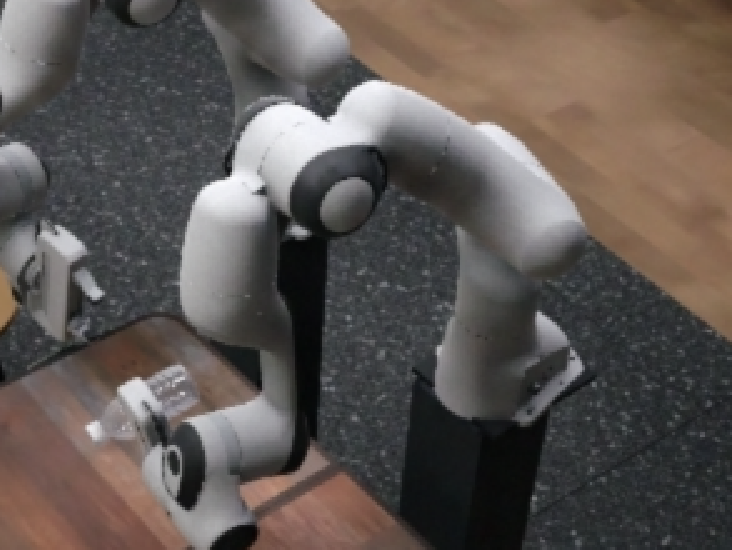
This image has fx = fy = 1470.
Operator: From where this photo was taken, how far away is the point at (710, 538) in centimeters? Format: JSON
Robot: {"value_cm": 297}
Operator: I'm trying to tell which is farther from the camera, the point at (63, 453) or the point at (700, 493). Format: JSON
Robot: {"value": "point at (700, 493)"}
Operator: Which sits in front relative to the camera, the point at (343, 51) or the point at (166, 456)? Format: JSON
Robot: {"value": "point at (166, 456)"}
